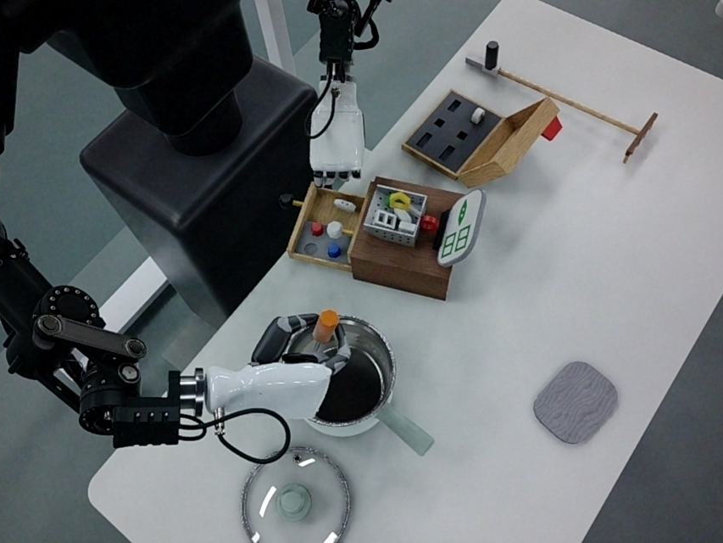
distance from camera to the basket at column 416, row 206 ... 98.8 cm
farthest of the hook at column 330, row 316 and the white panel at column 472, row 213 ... the white panel
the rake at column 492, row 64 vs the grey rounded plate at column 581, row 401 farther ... the rake
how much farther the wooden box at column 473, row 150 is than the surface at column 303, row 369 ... 43.8 cm
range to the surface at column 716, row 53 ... 228.2 cm
